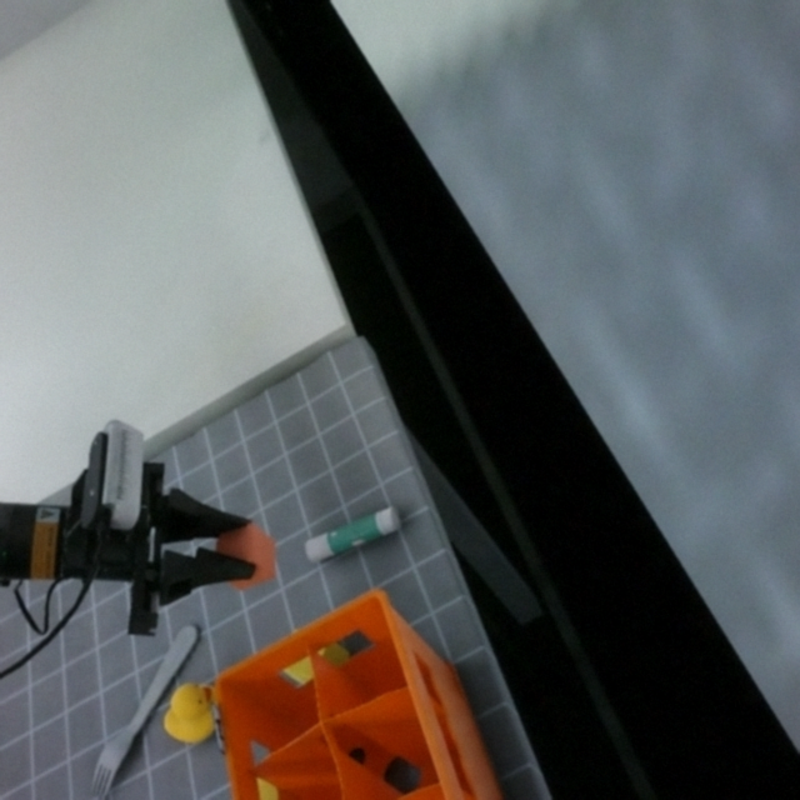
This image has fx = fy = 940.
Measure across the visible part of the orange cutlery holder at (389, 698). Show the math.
True size ≈ 17.6 cm
Opposite edges: (216, 695), (464, 695)
Size in pixels = 464 - 216 = 248 px
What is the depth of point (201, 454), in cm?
98.1
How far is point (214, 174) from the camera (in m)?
1.272
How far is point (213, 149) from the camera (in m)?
1.313
